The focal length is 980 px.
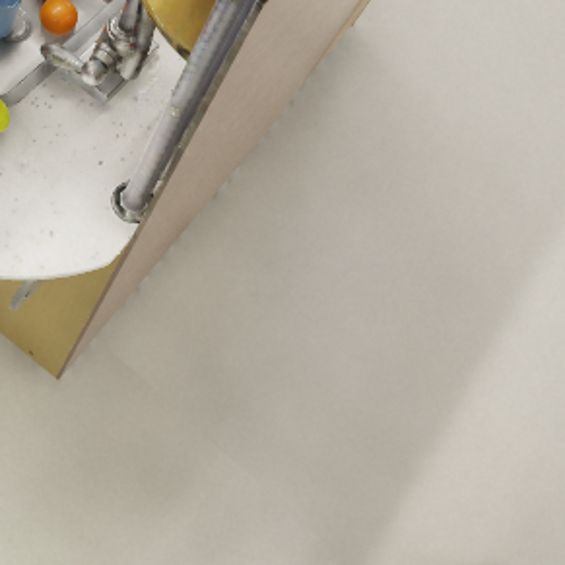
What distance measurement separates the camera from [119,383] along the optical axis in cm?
147.8

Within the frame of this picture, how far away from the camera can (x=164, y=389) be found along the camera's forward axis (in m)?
1.499

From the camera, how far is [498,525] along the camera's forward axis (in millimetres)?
1613

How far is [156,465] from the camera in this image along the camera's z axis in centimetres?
145.9

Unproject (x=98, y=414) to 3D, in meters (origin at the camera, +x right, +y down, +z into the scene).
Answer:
(-0.271, 0.191, 1.453)

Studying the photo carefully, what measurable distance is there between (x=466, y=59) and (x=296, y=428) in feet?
2.751

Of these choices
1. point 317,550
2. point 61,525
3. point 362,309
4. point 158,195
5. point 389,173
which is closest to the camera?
point 158,195

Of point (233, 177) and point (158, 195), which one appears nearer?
point (158, 195)

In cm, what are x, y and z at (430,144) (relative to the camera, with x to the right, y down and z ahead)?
(27.5, -25.7, 182.4)

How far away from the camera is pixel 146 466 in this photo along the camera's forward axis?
1.453 m

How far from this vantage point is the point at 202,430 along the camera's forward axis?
149.9cm

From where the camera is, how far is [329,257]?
65.79 inches

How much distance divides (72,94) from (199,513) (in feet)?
2.350

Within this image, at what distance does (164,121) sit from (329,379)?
867 mm

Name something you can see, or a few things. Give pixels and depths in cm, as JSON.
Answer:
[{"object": "tap lever", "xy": [92, 74], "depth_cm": 93.4}]

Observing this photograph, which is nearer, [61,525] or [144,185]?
[144,185]

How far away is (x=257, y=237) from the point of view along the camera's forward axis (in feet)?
5.371

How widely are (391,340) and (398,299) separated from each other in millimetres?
75
